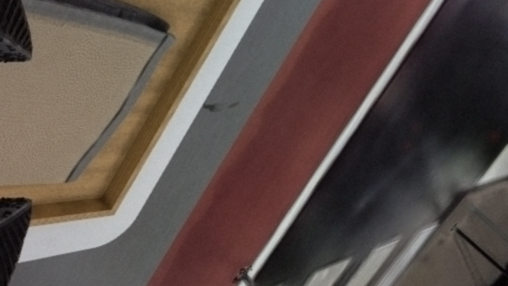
Query: Along the gripper's forward direction, how far do the fingertips have left to the wooden tray at (81, 210)?
Result: about 38.7 cm
Query: Along the gripper's forward direction, how far do the fingertips have left to the surface at (177, 77)?
Result: about 37.5 cm
Query: Along the gripper's forward direction, how far do the fingertips have left to the surface at (12, 63)?
Result: about 21.9 cm
Query: Along the gripper's forward direction, how far do the fingertips have left to the surface at (121, 163)?
Result: about 40.8 cm
Query: You're looking through the wrist camera. How would you move to aim straight at the surface at (12, 63)?
Result: left 11.1 cm, then up 4.4 cm
Query: Can you confirm the jaws are lined up with the surface at (177, 77) to within 3 cm?
Result: no
